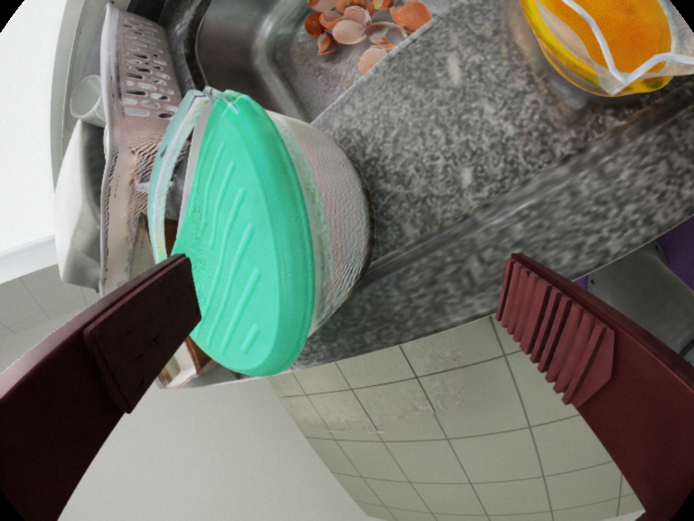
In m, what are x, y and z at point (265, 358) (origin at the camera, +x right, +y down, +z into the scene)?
(-0.040, 0.047, 0.129)

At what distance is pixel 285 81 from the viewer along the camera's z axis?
0.388 m

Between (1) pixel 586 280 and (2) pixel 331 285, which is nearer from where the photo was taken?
(2) pixel 331 285

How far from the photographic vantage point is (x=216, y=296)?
0.467ft

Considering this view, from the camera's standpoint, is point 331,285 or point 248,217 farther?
point 331,285

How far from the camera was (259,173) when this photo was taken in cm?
9.7

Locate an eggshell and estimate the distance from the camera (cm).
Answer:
[327, 42], 30.9 cm

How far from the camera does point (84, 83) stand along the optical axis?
0.861ft

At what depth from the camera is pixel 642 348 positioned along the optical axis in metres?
0.028

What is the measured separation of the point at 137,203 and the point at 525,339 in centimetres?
45.3

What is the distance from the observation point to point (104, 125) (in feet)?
1.099

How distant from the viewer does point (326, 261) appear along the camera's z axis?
12.7 centimetres

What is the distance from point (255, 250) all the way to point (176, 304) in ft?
0.143

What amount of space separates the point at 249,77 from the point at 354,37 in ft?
0.559

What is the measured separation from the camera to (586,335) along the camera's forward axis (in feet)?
0.137

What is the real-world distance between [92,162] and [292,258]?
1.730 ft

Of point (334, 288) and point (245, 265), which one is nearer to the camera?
point (245, 265)

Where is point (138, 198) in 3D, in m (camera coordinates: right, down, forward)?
(-0.294, -0.087, 0.323)
